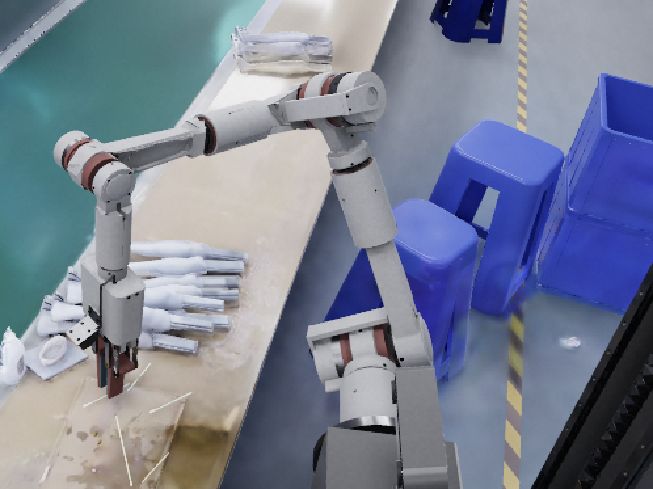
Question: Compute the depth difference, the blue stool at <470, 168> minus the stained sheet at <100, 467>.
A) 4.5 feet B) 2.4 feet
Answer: A) 4.5 feet

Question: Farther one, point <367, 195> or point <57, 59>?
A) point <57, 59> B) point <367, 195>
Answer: A) point <57, 59>

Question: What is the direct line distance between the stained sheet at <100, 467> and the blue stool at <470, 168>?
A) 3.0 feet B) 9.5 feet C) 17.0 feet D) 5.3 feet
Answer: D) 5.3 feet

